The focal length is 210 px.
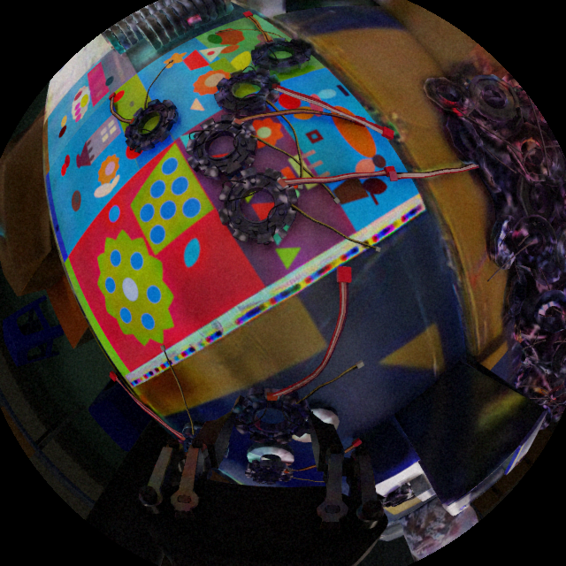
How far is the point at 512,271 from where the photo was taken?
0.15 meters

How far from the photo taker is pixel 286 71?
5.49 inches

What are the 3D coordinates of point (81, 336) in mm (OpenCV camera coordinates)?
(-786, 209, 548)

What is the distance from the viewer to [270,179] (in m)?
0.16

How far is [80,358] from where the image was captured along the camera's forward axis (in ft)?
3.19

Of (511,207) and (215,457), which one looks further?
(511,207)

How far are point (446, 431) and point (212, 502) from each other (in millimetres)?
220

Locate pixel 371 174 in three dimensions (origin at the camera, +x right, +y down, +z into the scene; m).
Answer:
(0.077, -0.094, 0.157)

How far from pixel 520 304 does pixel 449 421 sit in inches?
7.37

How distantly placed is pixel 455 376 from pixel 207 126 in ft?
1.22

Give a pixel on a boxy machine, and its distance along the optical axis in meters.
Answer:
[439,434], 0.134 meters

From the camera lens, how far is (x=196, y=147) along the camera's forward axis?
151mm

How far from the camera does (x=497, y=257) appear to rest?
5.56 inches

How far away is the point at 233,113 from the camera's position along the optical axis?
0.15 metres

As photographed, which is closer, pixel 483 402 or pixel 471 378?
pixel 483 402

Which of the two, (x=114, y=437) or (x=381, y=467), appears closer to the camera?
(x=381, y=467)

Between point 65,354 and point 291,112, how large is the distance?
204.2cm

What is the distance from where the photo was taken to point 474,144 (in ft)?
0.41
